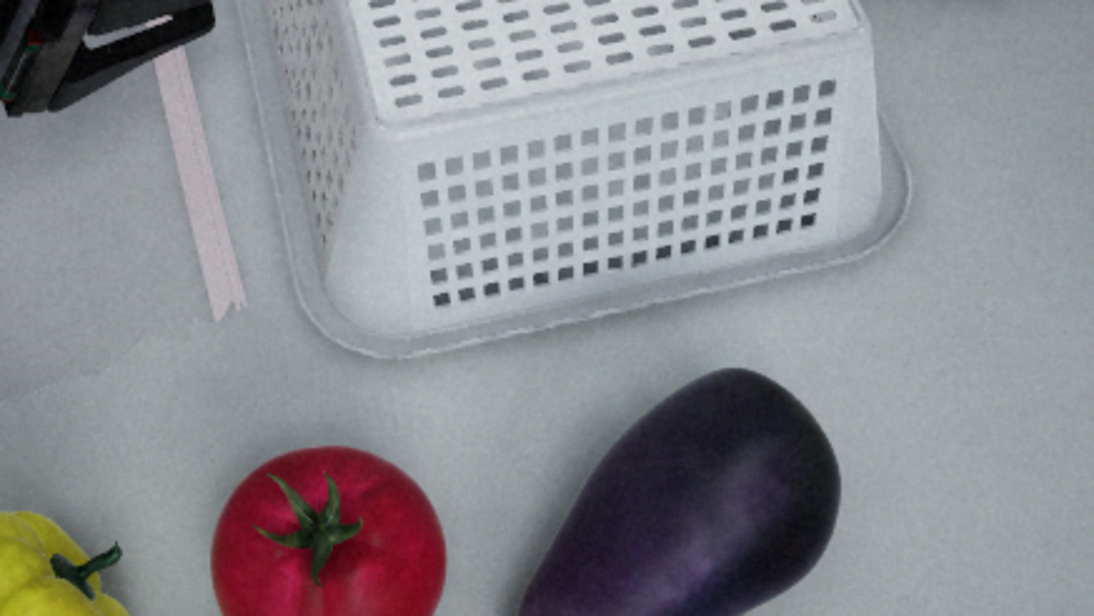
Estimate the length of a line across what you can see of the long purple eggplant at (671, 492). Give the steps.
Physical size ≈ 8.8 cm
Opposite edges: (578, 492), (841, 492)
Size in the image = 841 - 578 = 263 px
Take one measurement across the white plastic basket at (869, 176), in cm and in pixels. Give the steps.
Physical size ≈ 26.2 cm
Opposite edges: (262, 137), (865, 14)
Size in the image = sqrt((865 - 262)^2 + (137 - 14)^2) = 615 px
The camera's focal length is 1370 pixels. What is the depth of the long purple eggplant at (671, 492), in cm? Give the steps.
Depth = focal length * physical size / size in the image = 1370 * 8.8 / 263 = 45.8 cm
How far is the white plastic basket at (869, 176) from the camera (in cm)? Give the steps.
Depth = focal length * physical size / size in the image = 1370 * 26.2 / 615 = 58.4 cm
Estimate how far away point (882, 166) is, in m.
0.595
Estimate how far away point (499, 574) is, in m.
0.509
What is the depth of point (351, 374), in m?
0.552
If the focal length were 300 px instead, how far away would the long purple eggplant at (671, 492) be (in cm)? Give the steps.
Depth = focal length * physical size / size in the image = 300 * 8.8 / 263 = 10.0 cm
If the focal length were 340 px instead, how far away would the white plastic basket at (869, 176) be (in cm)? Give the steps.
Depth = focal length * physical size / size in the image = 340 * 26.2 / 615 = 14.5 cm
